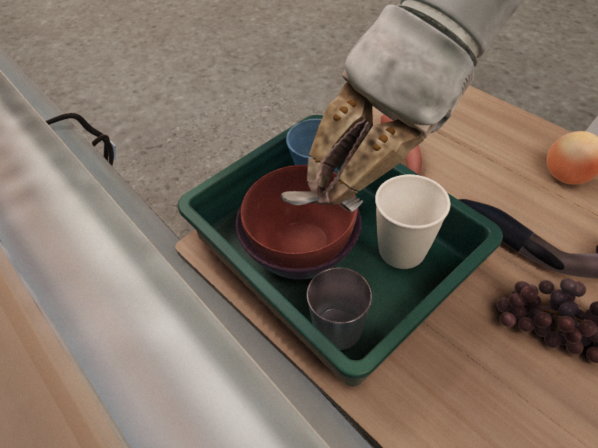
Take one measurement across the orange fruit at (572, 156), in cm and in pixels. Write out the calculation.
Actual size ≈ 7.5 cm
Opposite edges: (572, 132), (572, 184)
Size in the image = 184 - 132 = 52 px
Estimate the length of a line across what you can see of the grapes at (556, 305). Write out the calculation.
Actual size ≈ 7.6 cm
Opposite edges: (544, 340), (567, 278)
Size in the image = √((567 - 544)² + (340 - 278)²) = 66 px
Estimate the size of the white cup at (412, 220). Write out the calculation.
Actual size ≈ 11.9 cm
Opposite edges: (412, 175), (412, 267)
Size in the image = 267 - 175 = 92 px
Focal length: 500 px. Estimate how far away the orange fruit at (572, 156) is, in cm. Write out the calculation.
Depth = focal length × actual size / size in the image = 500 × 7.5 / 52 = 72.1 cm
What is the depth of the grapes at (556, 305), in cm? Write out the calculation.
Depth = focal length × actual size / size in the image = 500 × 7.6 / 66 = 57.6 cm
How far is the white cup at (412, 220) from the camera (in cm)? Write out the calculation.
Depth = focal length × actual size / size in the image = 500 × 11.9 / 92 = 64.7 cm
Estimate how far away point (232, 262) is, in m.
0.58
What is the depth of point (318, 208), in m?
0.67
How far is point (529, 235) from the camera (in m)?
0.64
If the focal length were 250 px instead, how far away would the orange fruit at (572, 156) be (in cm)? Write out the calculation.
Depth = focal length × actual size / size in the image = 250 × 7.5 / 52 = 36.1 cm
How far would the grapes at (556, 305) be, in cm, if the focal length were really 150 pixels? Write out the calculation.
Depth = focal length × actual size / size in the image = 150 × 7.6 / 66 = 17.3 cm
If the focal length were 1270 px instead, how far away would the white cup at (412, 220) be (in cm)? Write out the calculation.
Depth = focal length × actual size / size in the image = 1270 × 11.9 / 92 = 164.3 cm
